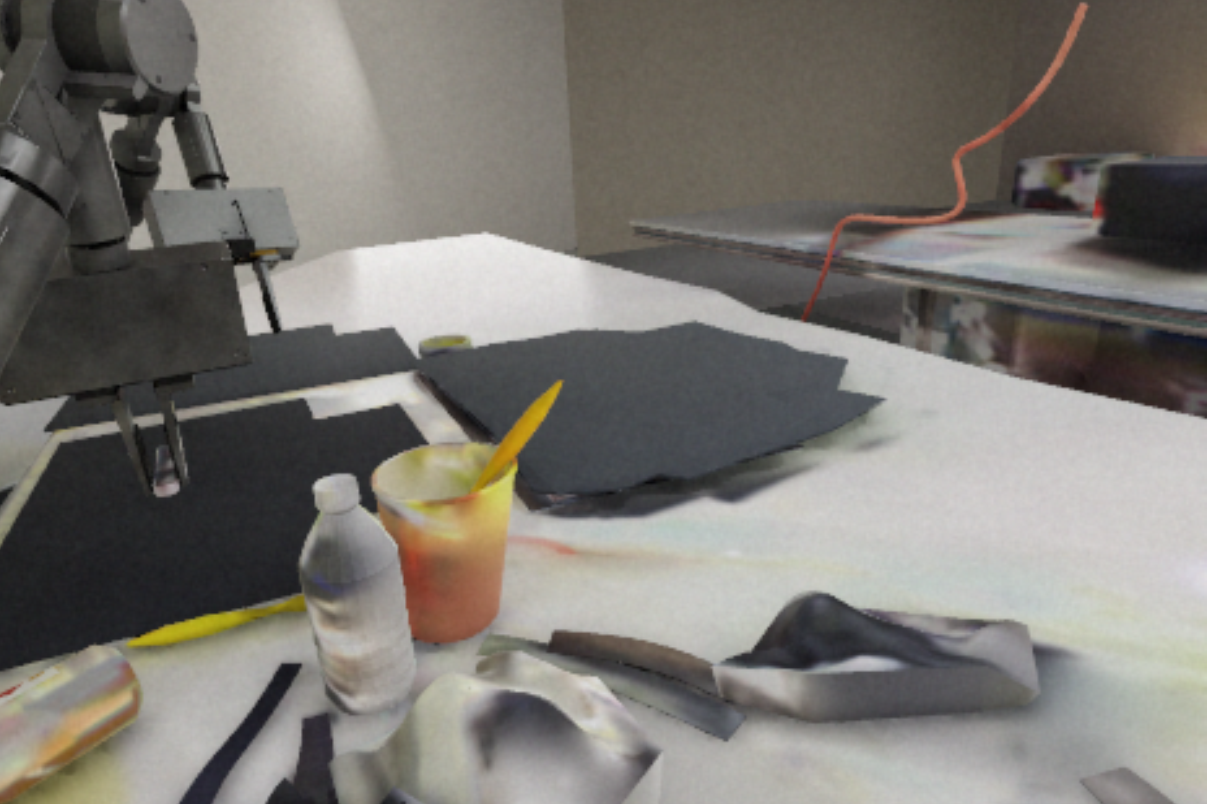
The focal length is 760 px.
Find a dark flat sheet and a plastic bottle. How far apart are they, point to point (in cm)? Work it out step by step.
Dark flat sheet: at (625, 383), depth ≈ 111.7 cm
Plastic bottle: at (344, 625), depth ≈ 50.4 cm
Offset in the image plane ≈ 31.4 cm
Depth offset = 111.7 - 50.4 = 61.3 cm
Total distance = sqrt(offset in the image plane^2 + depth offset^2) = sqrt(31.4^2 + 61.3^2) = 68.9 cm
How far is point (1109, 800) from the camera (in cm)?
42.4
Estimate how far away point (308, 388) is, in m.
1.298
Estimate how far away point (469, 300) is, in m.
1.917
